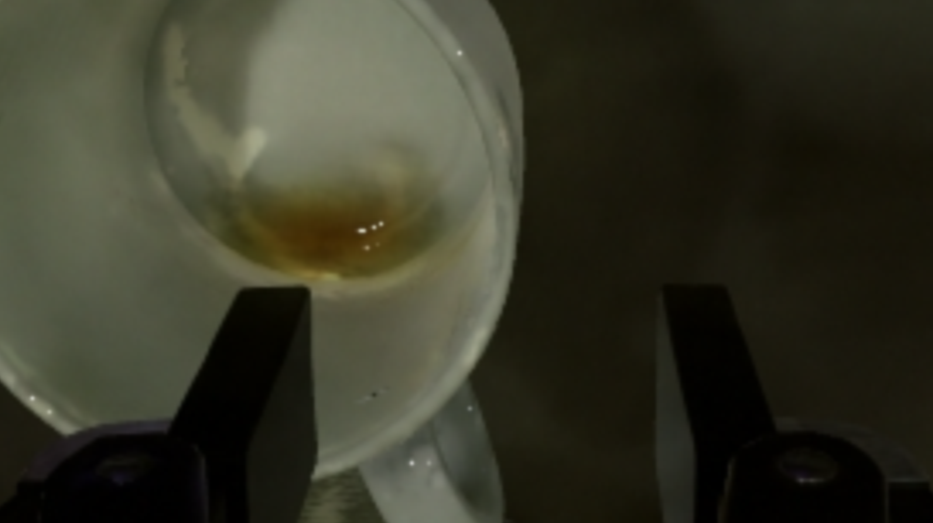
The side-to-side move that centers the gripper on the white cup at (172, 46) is 0.062 m left.
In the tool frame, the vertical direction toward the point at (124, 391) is down.
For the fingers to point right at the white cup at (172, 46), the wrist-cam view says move up.
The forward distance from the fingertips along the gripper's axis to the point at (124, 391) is 0.067 m.
